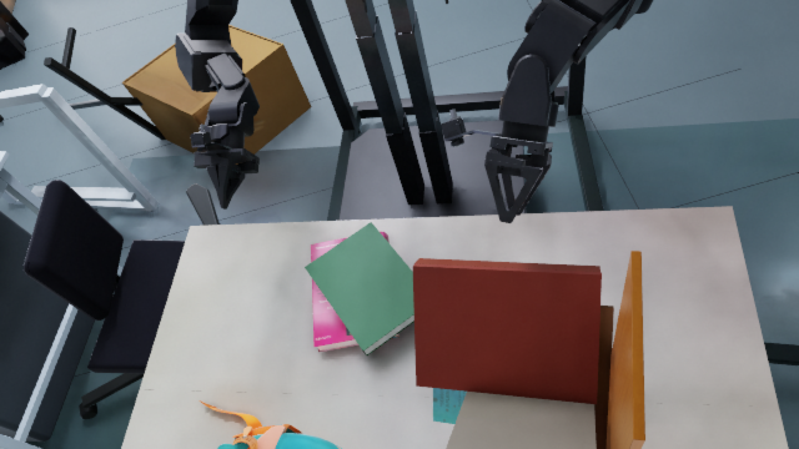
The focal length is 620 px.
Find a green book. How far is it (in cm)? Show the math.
Pixel: (376, 293)
Endpoints: (335, 311), (405, 262)
Size in the image = sqrt((405 - 335)^2 + (311 - 262)^2) = 85 px
Physical size: about 16.8 cm
Depth = focal length * physical size / size in the image = 620 * 16.8 / 85 = 122.5 cm
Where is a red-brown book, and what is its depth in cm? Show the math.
Pixel: (461, 304)
Endpoints: (414, 329), (599, 338)
Size in the image = sqrt((599 - 414)^2 + (338 - 329)^2) = 185 px
Physical size: about 23.1 cm
Depth = focal length * physical size / size in the image = 620 * 23.1 / 185 = 77.4 cm
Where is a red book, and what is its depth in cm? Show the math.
Pixel: (486, 262)
Endpoints: (415, 260), (600, 269)
Size in the image = sqrt((600 - 415)^2 + (269 - 260)^2) = 185 px
Physical size: about 23.3 cm
Depth = focal length * physical size / size in the image = 620 * 23.3 / 185 = 78.1 cm
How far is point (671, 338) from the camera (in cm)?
111.2
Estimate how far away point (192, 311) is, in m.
1.34
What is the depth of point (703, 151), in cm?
218.9
